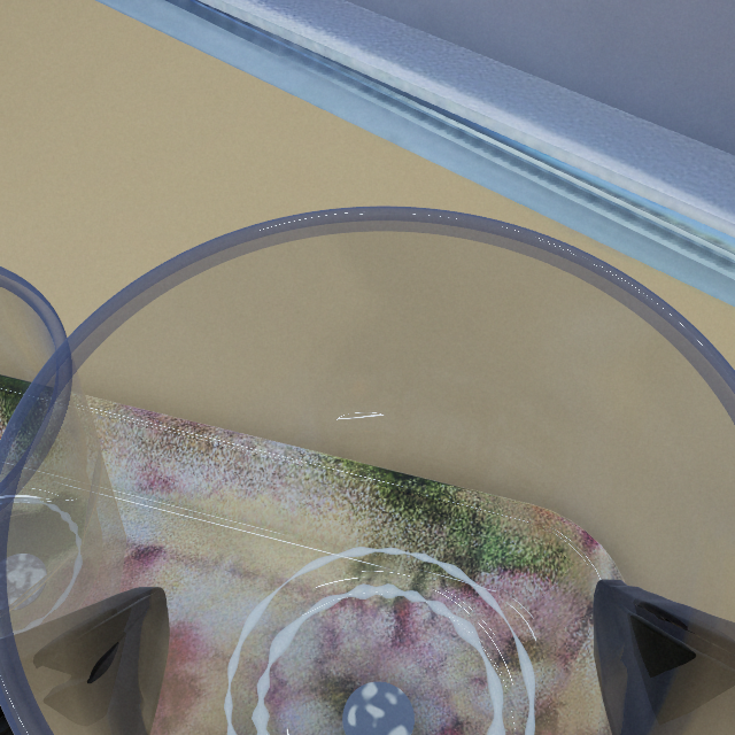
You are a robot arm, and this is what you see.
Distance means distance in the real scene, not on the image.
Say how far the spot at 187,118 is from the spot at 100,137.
31 mm.
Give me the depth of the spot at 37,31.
333 mm.
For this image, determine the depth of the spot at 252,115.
298 mm.
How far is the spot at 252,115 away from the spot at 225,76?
27 mm.
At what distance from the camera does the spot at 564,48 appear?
303 mm.
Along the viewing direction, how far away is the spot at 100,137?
292 mm.
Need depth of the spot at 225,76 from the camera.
313 mm.
